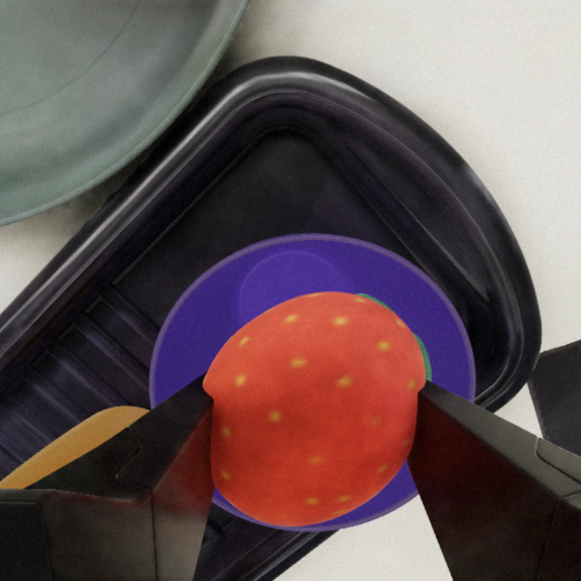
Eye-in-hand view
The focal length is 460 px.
Q: Do you know how wide the strawberry toy is (m)?
A: 0.041
